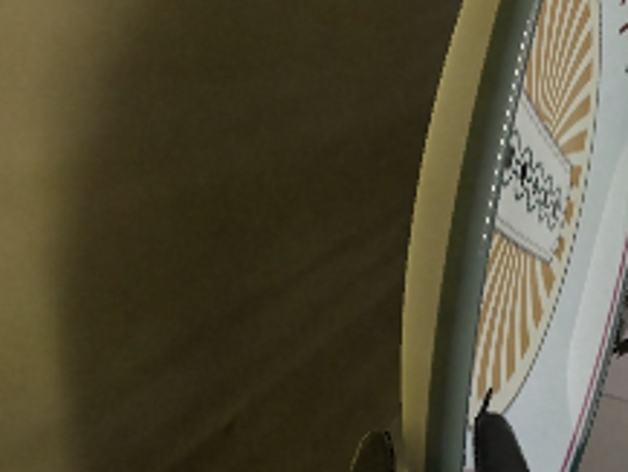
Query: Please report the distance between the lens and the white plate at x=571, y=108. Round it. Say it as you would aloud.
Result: Seventeen centimetres
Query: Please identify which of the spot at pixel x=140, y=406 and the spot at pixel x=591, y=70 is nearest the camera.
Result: The spot at pixel x=140, y=406
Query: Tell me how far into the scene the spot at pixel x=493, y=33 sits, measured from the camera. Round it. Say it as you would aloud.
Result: Six centimetres
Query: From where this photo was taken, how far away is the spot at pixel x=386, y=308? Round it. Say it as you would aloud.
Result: Seventeen centimetres
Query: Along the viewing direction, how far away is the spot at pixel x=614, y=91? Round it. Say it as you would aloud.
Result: Twenty centimetres
